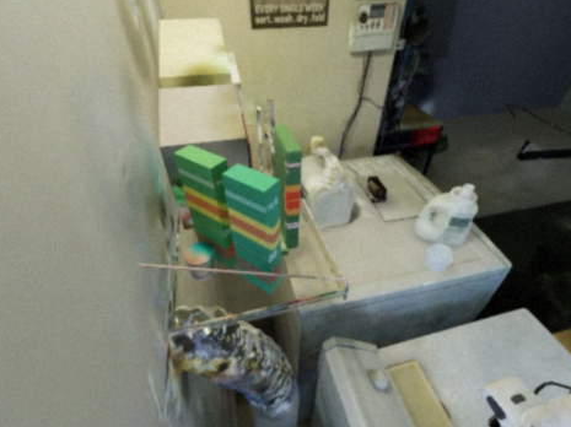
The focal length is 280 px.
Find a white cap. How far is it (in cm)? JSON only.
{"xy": [437, 250], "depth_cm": 86.2}
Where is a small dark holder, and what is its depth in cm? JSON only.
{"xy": [371, 192], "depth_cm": 109.7}
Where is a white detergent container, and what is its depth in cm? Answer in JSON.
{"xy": [462, 201], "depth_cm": 82.1}
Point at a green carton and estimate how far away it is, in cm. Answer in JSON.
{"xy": [254, 189], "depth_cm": 34.9}
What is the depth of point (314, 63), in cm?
113.8
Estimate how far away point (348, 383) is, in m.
0.55
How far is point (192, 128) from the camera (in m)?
0.51
